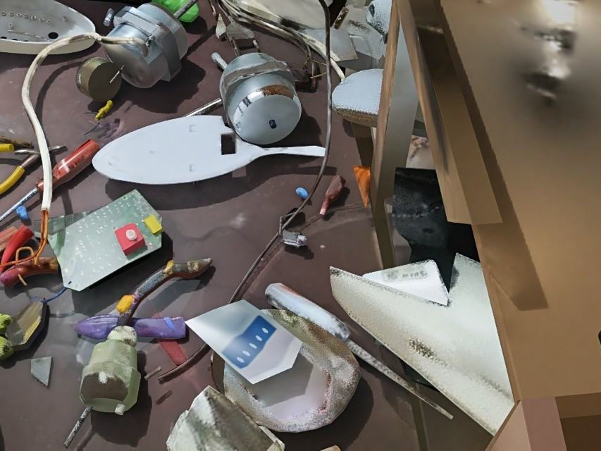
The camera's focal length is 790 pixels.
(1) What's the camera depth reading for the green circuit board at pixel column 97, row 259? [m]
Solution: 0.826
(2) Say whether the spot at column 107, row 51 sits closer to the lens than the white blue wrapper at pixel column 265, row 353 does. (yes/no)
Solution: no
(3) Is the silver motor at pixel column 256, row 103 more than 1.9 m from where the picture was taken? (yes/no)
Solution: no
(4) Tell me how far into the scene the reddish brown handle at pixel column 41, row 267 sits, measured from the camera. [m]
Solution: 0.832
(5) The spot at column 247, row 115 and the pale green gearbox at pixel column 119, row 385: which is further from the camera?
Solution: spot at column 247, row 115
